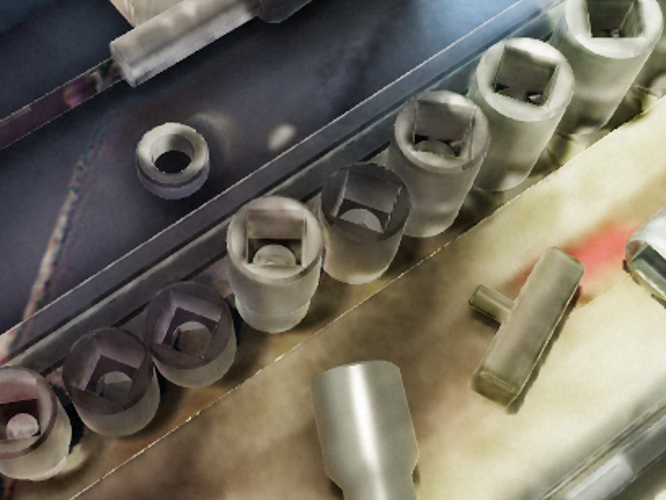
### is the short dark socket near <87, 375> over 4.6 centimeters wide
No.

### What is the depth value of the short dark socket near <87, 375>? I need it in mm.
Approximately 248 millimeters.

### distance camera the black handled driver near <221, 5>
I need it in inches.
Approximately 11 inches.

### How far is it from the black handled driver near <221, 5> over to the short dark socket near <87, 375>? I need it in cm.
Approximately 11 centimeters.

